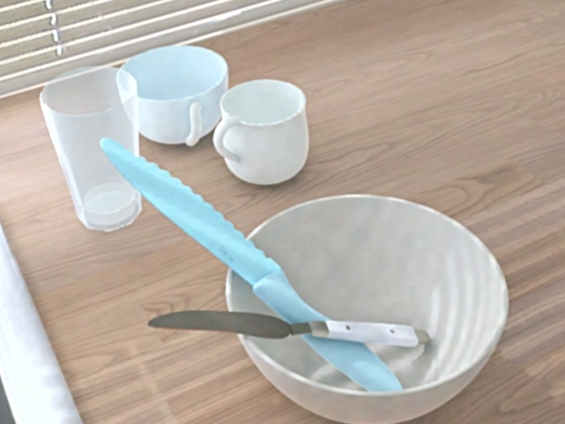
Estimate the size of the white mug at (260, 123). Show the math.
Physical size ~ 10.6 cm
Endpoints: (260, 80), (260, 184)
Apparent size = 184 - 80 = 104 px
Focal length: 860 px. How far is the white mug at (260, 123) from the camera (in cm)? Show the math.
Depth = focal length * physical size / apparent size = 860 * 10.6 / 104 = 87.7 cm
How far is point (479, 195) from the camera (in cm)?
81.0
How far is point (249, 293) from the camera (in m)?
0.642
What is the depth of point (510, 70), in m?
1.000
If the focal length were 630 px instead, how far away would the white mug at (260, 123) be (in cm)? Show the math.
Depth = focal length * physical size / apparent size = 630 * 10.6 / 104 = 64.2 cm
